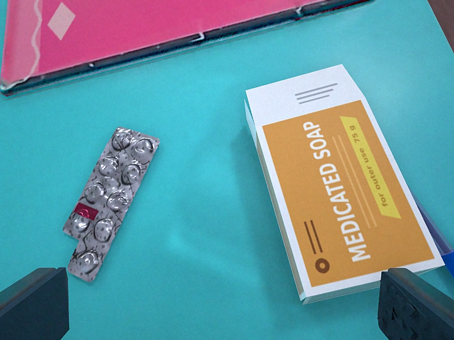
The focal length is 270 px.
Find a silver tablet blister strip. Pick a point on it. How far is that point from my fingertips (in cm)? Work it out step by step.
Where the fingertips would meet: pixel (222, 298), depth ≈ 8.1 cm
Silver tablet blister strip: pixel (102, 200), depth ≈ 17.0 cm
Forward = object depth - fingertip depth = 17.0 - 8.1 = 8.9 cm
Right of the fingertips ≈ -7.8 cm
Down from the fingertips ≈ -2.0 cm
Total distance = √(forward² + right² + down²) = √(8.9² + (-7.8)² + (-2.0)²) = 12.0 cm
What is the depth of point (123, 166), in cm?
17.7
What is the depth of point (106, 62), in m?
0.201
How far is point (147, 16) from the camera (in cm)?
21.0
